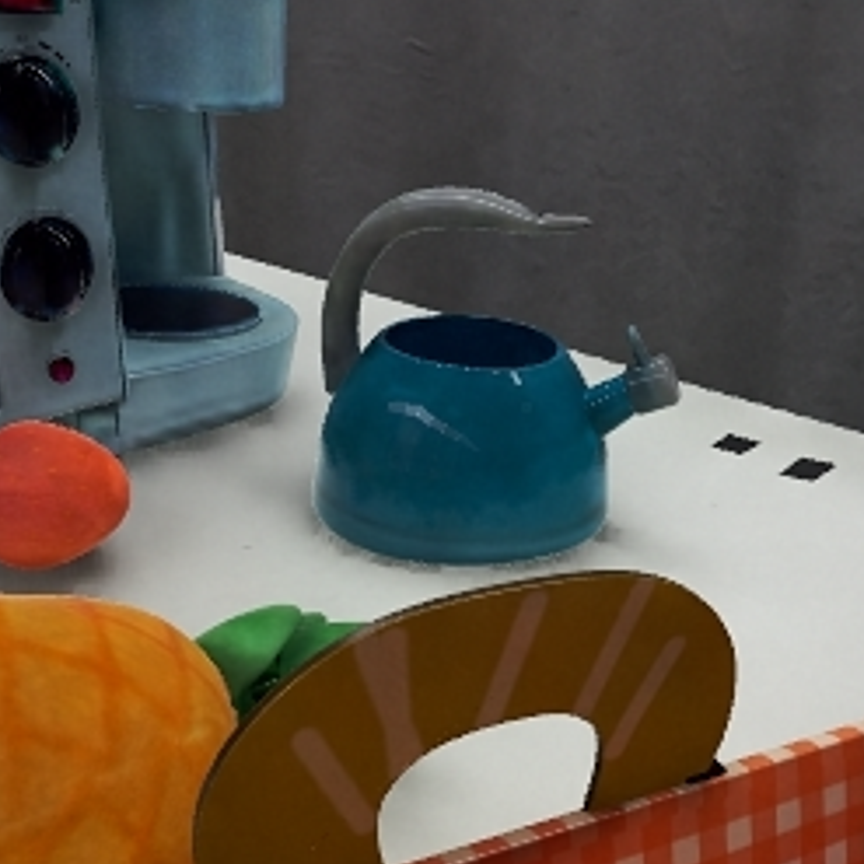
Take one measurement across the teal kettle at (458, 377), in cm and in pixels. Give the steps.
Physical size ≈ 14.3 cm
Edge pixels: (322, 369), (678, 390)
Size in the image = √((678 - 322)² + (390 - 369)²) = 357 px
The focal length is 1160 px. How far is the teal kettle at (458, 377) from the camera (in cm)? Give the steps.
Distance from the camera = focal length × physical size / size in the image = 1160 × 14.3 / 357 = 46.5 cm
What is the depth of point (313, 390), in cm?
60.7
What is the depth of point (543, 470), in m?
0.440
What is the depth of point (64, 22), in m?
0.411
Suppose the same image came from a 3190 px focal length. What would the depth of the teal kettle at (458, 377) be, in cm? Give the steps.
Distance from the camera = focal length × physical size / size in the image = 3190 × 14.3 / 357 = 127.8 cm
